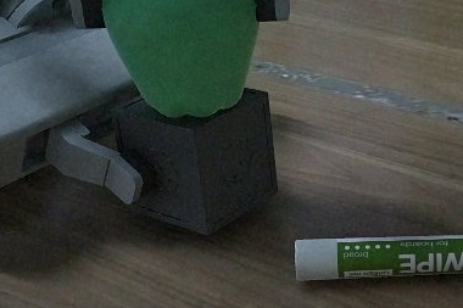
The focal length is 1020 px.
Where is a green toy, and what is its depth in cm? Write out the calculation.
Pixel: (167, 45)
Endpoints: (107, 31), (259, 25)
Apparent size = √((259 − 107)² + (31 − 25)²) = 152 px
Physical size ≈ 6.7 cm
Distance = focal length × physical size ÷ apparent size = 1020 × 6.7 ÷ 152 = 45.0 cm
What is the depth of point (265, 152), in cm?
50.1
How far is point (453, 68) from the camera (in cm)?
67.7
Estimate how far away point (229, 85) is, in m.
0.458
